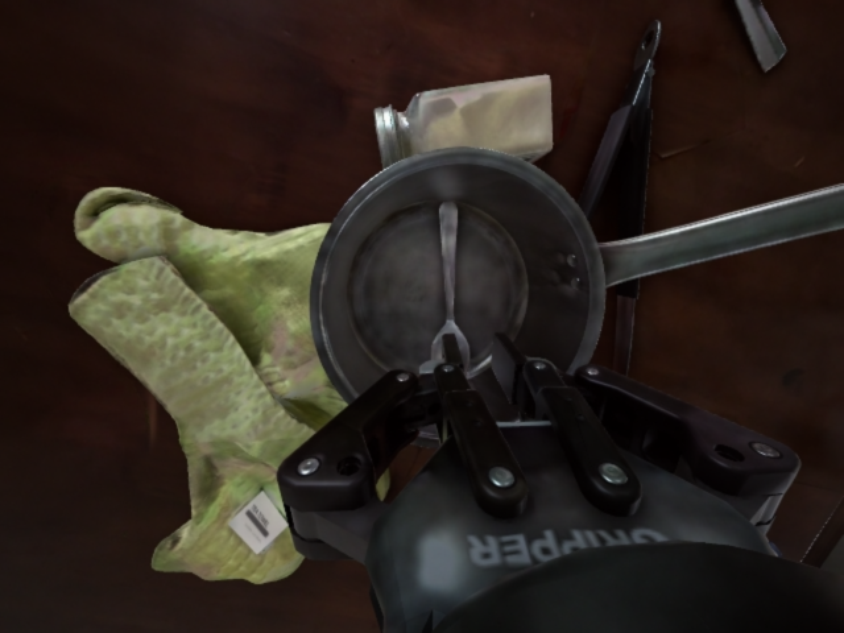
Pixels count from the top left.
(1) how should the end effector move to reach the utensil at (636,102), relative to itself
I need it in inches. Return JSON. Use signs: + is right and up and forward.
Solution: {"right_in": 4.7, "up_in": 5.5, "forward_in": 3.5}
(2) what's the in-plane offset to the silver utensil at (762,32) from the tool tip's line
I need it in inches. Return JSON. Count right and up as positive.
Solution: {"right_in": 8.0, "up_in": 7.2}
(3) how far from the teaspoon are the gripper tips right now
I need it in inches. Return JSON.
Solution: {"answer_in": 3.1}
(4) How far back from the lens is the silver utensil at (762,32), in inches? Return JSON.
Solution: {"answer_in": 8.1}
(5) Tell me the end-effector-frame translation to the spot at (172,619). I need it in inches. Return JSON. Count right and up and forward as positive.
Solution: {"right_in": -11.0, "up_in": -12.5, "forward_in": 1.7}
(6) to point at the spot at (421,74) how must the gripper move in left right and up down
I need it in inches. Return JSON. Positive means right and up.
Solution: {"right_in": -1.0, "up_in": 6.2}
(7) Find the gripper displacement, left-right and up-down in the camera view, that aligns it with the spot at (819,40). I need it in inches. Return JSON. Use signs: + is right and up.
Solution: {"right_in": 9.8, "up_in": 7.1}
